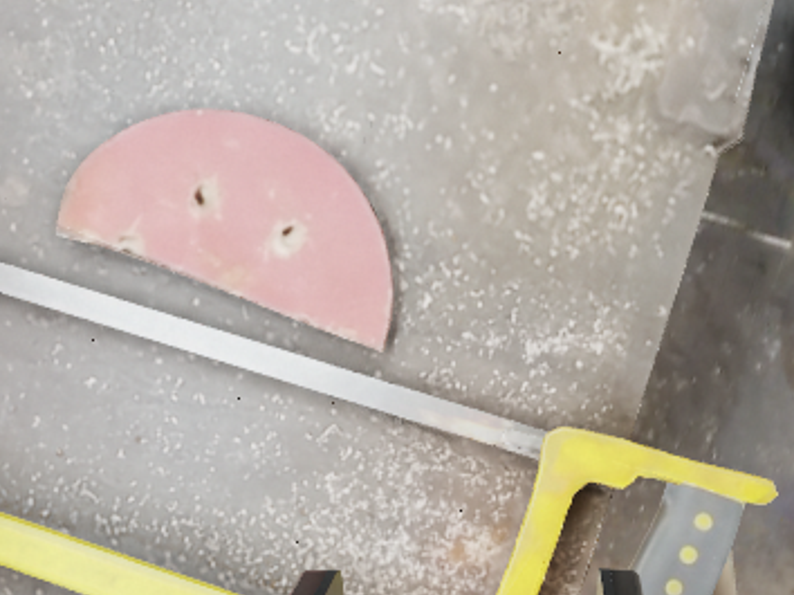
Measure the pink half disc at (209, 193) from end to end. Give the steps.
Real size ≈ 13.2 cm
Endpoints: (94, 152), (390, 259)
Size in the image = √((390 - 94)² + (259 - 152)²) = 315 px
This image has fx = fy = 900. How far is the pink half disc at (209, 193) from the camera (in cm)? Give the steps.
Depth = focal length × real size / size in the image = 900 × 13.2 / 315 = 37.7 cm
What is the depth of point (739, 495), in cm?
36.3
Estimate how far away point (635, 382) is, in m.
0.380
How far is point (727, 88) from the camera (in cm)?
36.2
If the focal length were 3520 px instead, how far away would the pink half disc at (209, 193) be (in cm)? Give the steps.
Depth = focal length × real size / size in the image = 3520 × 13.2 / 315 = 147.5 cm
